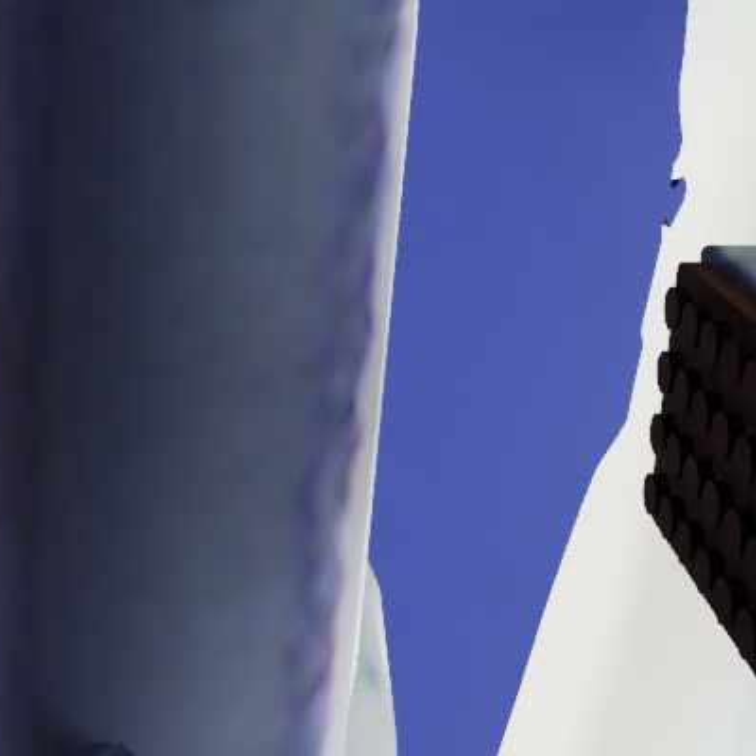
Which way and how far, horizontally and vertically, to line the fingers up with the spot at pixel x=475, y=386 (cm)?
Right: 5.8 centimeters; down: 8.4 centimeters
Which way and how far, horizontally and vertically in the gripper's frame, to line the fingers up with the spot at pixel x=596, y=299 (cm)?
Right: 9.6 centimeters; down: 7.0 centimeters
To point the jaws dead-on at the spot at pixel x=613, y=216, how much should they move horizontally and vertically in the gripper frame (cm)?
Right: 10.1 centimeters; down: 4.9 centimeters
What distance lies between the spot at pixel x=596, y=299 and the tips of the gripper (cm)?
~28.2 centimeters
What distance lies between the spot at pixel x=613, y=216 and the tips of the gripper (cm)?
~28.7 centimeters
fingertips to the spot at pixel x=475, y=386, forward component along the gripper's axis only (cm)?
~22.4 centimeters
